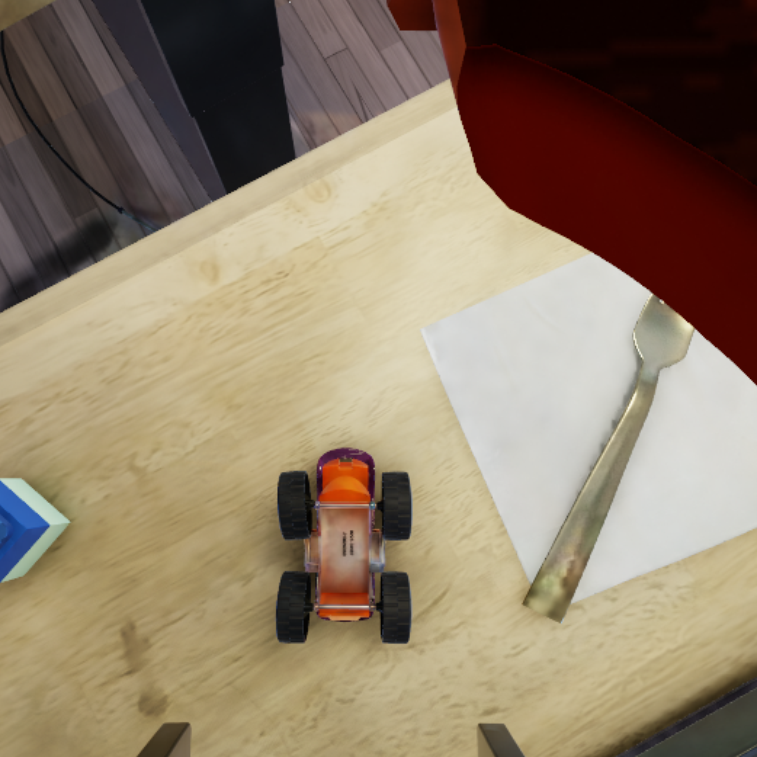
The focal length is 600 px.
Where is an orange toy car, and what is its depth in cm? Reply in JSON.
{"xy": [343, 594], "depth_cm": 25.3}
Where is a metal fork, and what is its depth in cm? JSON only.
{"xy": [549, 597], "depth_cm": 26.9}
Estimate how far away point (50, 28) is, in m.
1.299
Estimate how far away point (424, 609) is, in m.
0.272
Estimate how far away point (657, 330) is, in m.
0.284
